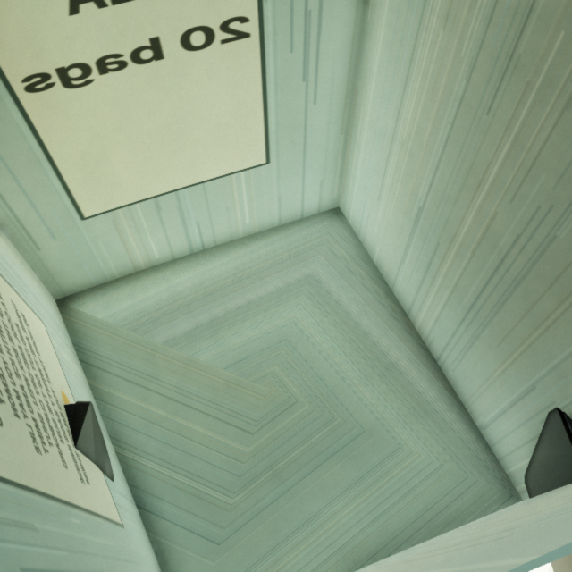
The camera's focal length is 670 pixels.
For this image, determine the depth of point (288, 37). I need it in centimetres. From the viewpoint of this photo, point (288, 37) is 10.5cm away.
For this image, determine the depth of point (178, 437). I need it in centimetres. From the viewpoint of this photo, point (178, 437) is 13.7cm away.
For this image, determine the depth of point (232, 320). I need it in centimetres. From the viewpoint of this photo, point (232, 320) is 14.8cm away.
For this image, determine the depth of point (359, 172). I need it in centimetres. From the viewpoint of this photo, point (359, 172) is 13.8cm away.
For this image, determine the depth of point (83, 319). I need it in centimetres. From the viewpoint of this photo, point (83, 319) is 14.8cm away.
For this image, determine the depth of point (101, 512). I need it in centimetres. From the viewpoint of this photo, point (101, 512) is 9.4cm away.
